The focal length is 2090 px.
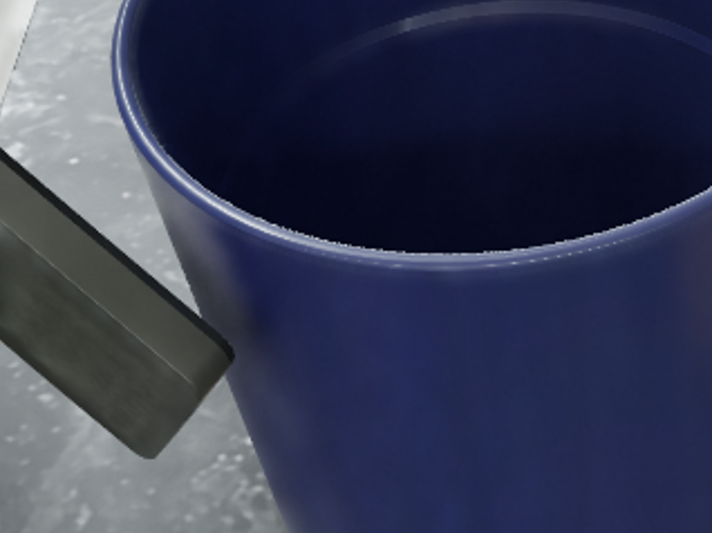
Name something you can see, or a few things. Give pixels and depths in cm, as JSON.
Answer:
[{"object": "dark blue cup", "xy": [587, 413], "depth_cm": 21.7}]

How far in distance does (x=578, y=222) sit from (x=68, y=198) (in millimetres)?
128

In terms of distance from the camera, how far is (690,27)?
0.862 ft

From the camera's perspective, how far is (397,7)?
271mm

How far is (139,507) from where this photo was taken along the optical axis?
1.099 feet

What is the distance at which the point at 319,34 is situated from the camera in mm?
267

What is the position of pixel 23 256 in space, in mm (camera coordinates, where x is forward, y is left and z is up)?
(214, 34, 1)

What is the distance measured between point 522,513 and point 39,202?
63mm

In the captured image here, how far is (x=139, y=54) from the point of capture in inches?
9.18

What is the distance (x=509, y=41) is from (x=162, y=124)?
0.058 meters

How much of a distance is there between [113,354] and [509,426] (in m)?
0.042

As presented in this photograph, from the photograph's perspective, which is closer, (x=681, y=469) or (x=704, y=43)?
(x=681, y=469)

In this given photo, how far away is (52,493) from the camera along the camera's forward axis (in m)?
0.339

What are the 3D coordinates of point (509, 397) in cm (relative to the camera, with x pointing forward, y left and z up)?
(21.3, -1.6, -1.3)

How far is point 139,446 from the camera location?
22.8 cm

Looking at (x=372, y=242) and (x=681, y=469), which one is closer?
(x=681, y=469)

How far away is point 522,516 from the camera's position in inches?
9.06
